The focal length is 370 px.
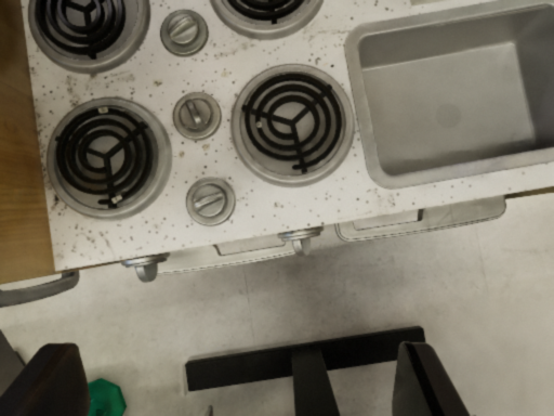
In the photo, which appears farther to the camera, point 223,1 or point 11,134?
point 223,1

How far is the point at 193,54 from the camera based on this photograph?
0.414 metres

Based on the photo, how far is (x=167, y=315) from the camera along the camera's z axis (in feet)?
3.144

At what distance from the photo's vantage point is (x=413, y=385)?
7.2 cm

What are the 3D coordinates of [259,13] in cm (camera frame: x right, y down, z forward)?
(-1.9, -20.8, 39.8)

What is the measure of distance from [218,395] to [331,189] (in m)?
0.765

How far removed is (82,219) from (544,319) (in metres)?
1.073

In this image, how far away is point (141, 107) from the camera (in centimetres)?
40.1

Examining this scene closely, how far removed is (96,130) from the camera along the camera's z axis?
15.43 inches

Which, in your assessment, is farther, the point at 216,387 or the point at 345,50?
the point at 216,387

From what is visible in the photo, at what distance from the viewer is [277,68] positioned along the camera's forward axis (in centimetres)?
39.9

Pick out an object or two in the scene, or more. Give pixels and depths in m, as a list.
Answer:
- hob knob [187,26]: 0.400 m
- oven knob [300,245]: 0.431 m
- curved grey handle [13,297]: 0.392 m

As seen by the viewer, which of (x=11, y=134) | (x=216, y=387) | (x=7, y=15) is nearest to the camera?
(x=11, y=134)

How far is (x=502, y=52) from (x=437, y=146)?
0.147 m

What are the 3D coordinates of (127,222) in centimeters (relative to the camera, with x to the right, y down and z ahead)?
(-16.3, 1.6, 40.4)

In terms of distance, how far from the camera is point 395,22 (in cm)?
40.9

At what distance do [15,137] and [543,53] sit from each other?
0.590 m

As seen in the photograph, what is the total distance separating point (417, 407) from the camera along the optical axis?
70 millimetres
